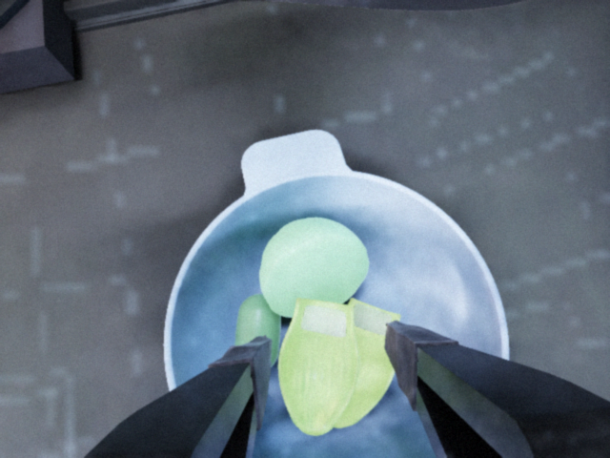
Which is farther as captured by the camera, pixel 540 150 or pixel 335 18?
pixel 335 18

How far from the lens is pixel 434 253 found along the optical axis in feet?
0.55

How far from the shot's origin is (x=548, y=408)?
0.237ft

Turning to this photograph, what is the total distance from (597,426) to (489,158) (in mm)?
171

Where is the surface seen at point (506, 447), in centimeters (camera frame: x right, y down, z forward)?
(3.7, 4.0, 7.3)

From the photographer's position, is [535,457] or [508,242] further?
[508,242]

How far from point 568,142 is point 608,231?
0.168ft

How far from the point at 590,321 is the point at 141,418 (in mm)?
202

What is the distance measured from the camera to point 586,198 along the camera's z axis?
207 mm

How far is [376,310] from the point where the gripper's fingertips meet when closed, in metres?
0.04

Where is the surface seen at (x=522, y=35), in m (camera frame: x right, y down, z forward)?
(0.129, -0.114, 0.235)

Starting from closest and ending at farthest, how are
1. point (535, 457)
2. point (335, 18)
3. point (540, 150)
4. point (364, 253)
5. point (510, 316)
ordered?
point (535, 457)
point (364, 253)
point (510, 316)
point (540, 150)
point (335, 18)

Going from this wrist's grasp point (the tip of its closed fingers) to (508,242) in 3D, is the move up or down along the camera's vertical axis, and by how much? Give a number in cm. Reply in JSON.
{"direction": "up", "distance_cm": 3.1}

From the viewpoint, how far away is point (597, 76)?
22.7cm

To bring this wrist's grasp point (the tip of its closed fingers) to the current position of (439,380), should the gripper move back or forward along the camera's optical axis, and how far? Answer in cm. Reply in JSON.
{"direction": "back", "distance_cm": 4.3}

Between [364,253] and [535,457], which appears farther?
[364,253]

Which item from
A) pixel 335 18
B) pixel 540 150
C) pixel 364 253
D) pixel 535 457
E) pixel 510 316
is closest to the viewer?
pixel 535 457

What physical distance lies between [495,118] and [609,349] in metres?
0.13

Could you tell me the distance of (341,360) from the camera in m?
0.17

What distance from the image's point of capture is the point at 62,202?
20.9 centimetres

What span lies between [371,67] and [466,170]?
0.264ft

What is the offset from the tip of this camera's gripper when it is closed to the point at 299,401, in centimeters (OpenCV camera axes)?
(-1.1, 3.5, 2.5)

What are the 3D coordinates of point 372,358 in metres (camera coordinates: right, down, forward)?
(0.030, 0.058, 0.179)

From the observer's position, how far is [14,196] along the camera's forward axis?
0.21 metres

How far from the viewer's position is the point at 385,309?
0.19 metres

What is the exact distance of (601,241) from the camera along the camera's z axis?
201 mm

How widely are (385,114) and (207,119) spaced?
0.327 ft
